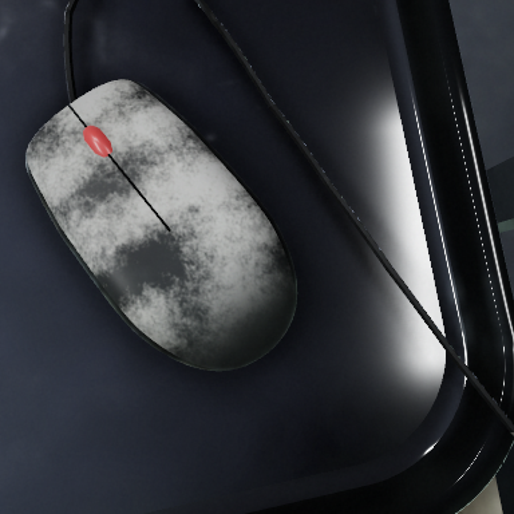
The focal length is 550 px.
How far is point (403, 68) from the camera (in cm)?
21.1
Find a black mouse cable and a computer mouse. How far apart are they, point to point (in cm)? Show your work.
Black mouse cable: at (362, 229), depth ≈ 19.5 cm
Computer mouse: at (123, 197), depth ≈ 16.5 cm
Offset across the image ≈ 7.7 cm
Depth offset = 19.5 - 16.5 = 3.0 cm
Distance = sqrt(offset across the image^2 + depth offset^2) = sqrt(7.7^2 + 3.0^2) = 8.3 cm
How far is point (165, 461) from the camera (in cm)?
19.2
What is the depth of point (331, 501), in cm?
19.1
